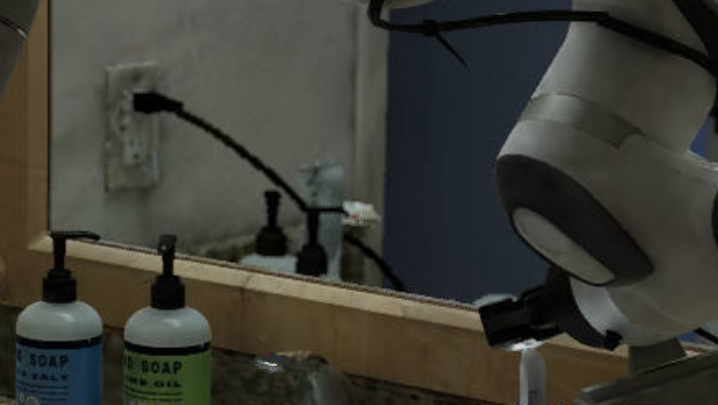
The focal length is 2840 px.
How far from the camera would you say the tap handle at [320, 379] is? 2.12m
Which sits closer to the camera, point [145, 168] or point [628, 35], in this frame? point [628, 35]
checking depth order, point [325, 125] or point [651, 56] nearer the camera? point [651, 56]
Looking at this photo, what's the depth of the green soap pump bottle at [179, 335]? 2.17m
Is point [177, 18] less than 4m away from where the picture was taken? yes
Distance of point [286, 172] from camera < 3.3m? yes
